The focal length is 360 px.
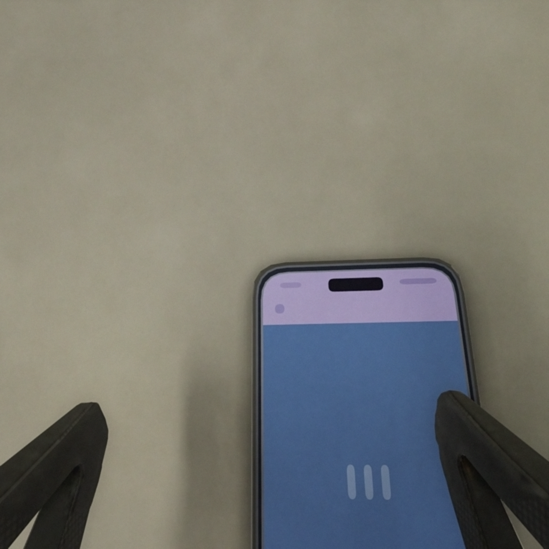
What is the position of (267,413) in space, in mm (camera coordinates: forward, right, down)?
(123, -2, 48)

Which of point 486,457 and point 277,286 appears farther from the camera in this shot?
point 277,286

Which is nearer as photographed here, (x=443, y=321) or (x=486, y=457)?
(x=486, y=457)

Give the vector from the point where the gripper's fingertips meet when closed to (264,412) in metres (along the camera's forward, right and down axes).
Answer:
(0.023, -0.002, 0.010)

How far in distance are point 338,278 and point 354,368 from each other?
0.107ft

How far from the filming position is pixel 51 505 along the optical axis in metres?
0.084

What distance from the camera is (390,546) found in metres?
0.110

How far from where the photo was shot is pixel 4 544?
0.207ft

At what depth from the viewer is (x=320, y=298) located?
0.131 meters

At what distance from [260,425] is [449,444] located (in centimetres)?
5.9

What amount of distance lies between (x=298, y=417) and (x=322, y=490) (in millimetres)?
23

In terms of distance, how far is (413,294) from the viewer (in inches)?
5.05

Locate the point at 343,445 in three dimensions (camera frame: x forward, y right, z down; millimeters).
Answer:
(118, 23, 57)

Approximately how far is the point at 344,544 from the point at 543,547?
66mm

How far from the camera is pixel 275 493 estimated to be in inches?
4.60

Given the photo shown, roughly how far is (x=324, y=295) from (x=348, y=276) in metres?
0.011

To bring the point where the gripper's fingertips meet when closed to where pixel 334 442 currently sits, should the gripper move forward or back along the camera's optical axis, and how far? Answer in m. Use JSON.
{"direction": "forward", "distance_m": 0.019}

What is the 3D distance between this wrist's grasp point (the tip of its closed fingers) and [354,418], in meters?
0.036

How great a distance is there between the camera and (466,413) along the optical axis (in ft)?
0.282

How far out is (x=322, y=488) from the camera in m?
0.116

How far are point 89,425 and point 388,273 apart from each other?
10.5 cm

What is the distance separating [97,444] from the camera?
0.095m

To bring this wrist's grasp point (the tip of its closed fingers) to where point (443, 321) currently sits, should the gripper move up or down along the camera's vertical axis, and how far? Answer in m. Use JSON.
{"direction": "up", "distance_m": 0.021}

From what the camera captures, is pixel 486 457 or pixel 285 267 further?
pixel 285 267

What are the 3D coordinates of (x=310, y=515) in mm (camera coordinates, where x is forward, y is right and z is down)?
(114, 11, 77)
